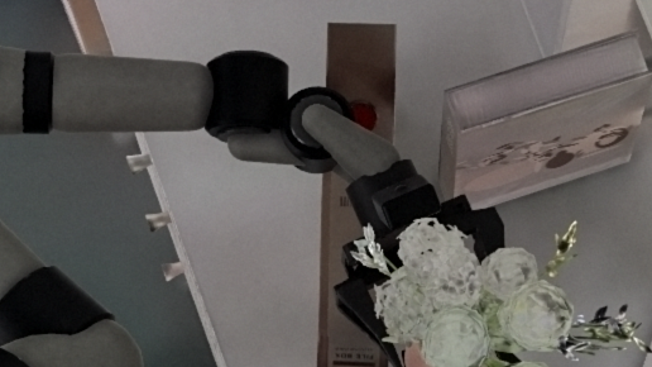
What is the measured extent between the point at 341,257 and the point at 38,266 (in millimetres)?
242

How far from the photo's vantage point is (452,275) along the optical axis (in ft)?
7.16

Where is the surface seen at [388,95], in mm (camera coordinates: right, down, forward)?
(51, -71, 2538)

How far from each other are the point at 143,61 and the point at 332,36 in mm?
211

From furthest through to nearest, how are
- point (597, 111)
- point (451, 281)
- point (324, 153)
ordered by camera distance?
point (597, 111) > point (324, 153) > point (451, 281)

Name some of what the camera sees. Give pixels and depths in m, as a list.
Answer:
- grey book (602, 113): 2.571 m

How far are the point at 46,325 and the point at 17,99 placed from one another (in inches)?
8.06

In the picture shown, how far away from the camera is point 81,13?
123.93 inches

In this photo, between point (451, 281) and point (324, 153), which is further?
point (324, 153)

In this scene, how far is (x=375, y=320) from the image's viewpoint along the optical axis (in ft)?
7.72

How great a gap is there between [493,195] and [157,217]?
518 millimetres

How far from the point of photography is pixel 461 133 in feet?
8.18

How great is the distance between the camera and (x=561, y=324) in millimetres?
2182

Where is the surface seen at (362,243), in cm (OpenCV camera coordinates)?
(2.5, 4.2, 220.5)

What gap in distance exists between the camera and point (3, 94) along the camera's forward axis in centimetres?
237.5

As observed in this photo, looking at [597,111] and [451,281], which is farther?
[597,111]

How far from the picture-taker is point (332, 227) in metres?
2.51

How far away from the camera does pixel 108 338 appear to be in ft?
7.43
